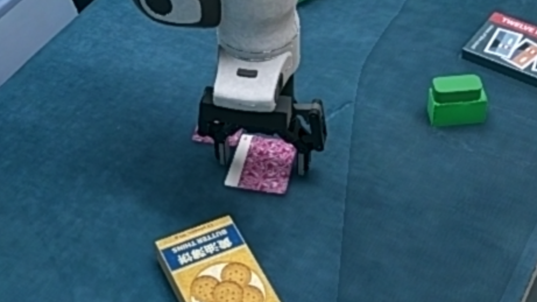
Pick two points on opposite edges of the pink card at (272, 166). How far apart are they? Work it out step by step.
Actual span ≈ 5.7 cm
Edges: (244, 159), (290, 171)
Span in pixels = √((290 − 244)² + (171 − 159)²) = 48 px
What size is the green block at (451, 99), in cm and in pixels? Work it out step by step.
Actual span ≈ 7.0 cm
Edges: (428, 102), (486, 97)
Span in pixels = √((486 − 428)² + (102 − 97)²) = 58 px
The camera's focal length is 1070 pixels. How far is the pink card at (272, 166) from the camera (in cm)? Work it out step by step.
Depth = focal length × actual span ÷ span in pixels = 1070 × 5.7 ÷ 48 = 127.1 cm
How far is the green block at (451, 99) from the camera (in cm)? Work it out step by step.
Depth = focal length × actual span ÷ span in pixels = 1070 × 7.0 ÷ 58 = 129.1 cm
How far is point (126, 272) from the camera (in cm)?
115.1
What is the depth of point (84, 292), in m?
1.13
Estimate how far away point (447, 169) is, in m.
1.25
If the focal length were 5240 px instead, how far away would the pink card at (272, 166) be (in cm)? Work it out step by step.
Depth = focal length × actual span ÷ span in pixels = 5240 × 5.7 ÷ 48 = 622.2 cm
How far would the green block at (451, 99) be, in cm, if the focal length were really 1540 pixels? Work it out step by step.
Depth = focal length × actual span ÷ span in pixels = 1540 × 7.0 ÷ 58 = 185.9 cm
